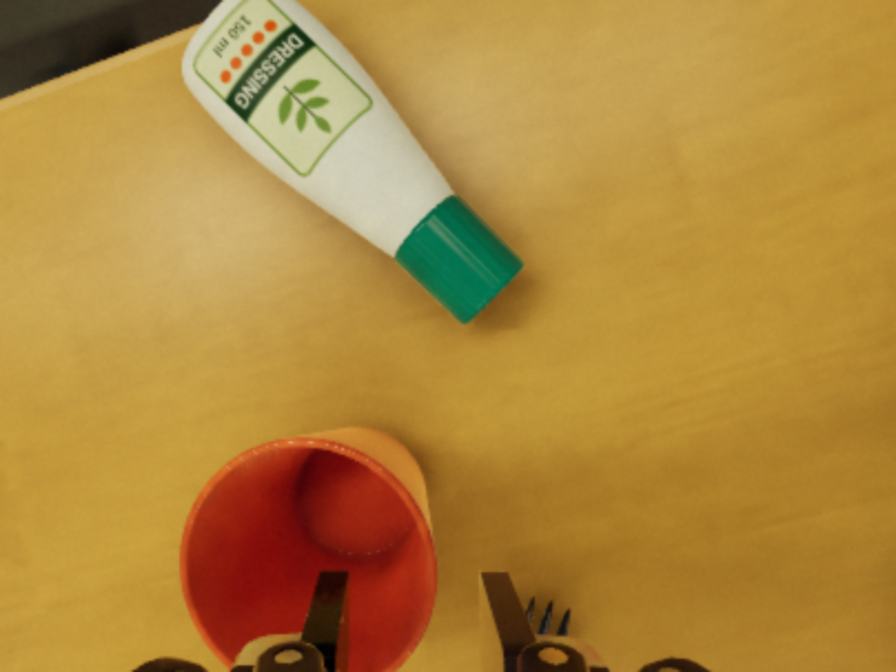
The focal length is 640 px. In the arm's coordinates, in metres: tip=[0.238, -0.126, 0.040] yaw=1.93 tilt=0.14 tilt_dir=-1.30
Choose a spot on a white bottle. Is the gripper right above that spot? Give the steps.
White bottle: at (267, 80)
Going straight down, the gripper lands at: (426, 556)
Error right in the image ≈ -0.060 m
Error up in the image ≈ 0.156 m
Image right, in the arm's axes = (cos(yaw), sin(yaw)) = (cos(1.93), sin(1.93)) = (-0.352, 0.936)
Image up, in the arm's axes = (-sin(yaw), cos(yaw)) = (-0.936, -0.352)
Move = error right × image right + error up × image up = -0.060 × (-0.352, 0.936) + 0.156 × (-0.936, -0.352) = (-0.125, -0.111) m
Target = tip + move = (0.238, -0.126) + (-0.125, -0.111) = (0.113, -0.237) m
Length of the move = √((-0.125)² + (-0.111)²) = 0.167 m
Lined up (within 0.02 m)? 0.167 ≥ 0.02, so no
